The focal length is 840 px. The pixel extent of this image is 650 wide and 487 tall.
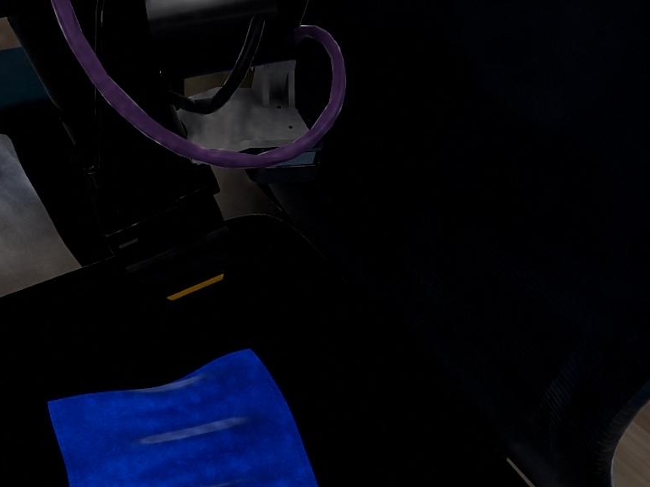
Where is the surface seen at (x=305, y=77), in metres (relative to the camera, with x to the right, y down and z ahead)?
(-0.018, -0.153, 0.773)

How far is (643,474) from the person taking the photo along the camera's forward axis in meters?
1.42

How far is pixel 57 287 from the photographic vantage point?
819 millimetres

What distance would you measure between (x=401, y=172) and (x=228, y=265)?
25.0 cm

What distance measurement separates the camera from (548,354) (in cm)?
61.7

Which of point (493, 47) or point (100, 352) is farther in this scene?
point (100, 352)

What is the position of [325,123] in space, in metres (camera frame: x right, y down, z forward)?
(0.000, -0.053, 0.372)

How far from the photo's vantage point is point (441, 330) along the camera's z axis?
0.75 metres

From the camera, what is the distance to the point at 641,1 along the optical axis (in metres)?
0.55

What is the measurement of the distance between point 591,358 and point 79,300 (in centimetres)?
48.1

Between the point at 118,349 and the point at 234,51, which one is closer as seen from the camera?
the point at 234,51

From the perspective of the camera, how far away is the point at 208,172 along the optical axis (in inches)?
17.90

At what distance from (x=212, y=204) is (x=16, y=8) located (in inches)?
6.07

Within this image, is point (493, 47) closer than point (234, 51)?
No

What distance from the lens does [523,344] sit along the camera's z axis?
0.64m

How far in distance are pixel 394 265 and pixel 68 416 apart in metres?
0.32

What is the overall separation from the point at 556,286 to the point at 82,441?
1.334 ft

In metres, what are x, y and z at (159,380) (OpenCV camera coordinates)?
(-0.151, 0.125, 0.762)

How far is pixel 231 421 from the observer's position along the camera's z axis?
735 mm

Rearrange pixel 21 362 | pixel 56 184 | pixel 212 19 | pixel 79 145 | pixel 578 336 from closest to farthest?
pixel 212 19 < pixel 79 145 < pixel 578 336 < pixel 21 362 < pixel 56 184

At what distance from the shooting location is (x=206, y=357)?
78.9 cm

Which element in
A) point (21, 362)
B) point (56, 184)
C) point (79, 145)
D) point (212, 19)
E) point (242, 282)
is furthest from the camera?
point (242, 282)

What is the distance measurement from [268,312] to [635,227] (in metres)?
0.39
